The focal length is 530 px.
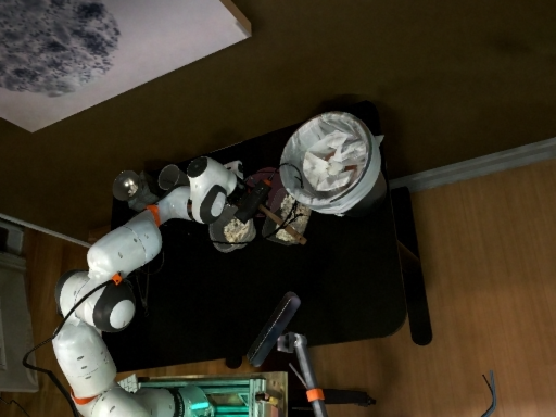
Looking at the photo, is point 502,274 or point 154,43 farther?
point 502,274

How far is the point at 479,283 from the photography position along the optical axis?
2150 millimetres

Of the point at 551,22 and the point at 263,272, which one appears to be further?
the point at 263,272

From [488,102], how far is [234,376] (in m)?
1.27

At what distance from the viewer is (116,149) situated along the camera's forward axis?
2060mm

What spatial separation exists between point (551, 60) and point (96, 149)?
1.62m

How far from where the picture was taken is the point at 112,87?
1627 mm

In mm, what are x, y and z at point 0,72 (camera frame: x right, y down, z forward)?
(-799, -393, 1538)

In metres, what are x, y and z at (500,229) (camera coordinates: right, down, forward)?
(0.907, 0.086, 2.180)

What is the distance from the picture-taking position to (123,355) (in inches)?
78.31

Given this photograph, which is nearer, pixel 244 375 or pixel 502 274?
pixel 244 375

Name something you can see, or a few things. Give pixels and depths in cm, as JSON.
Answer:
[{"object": "trash bin", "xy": [371, 196], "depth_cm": 157.4}]

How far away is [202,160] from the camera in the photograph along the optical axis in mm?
1458

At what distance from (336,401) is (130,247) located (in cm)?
127.2

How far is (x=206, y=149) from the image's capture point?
2.09 meters

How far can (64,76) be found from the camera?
1.57 meters

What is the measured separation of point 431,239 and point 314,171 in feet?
3.11

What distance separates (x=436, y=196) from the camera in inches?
93.00
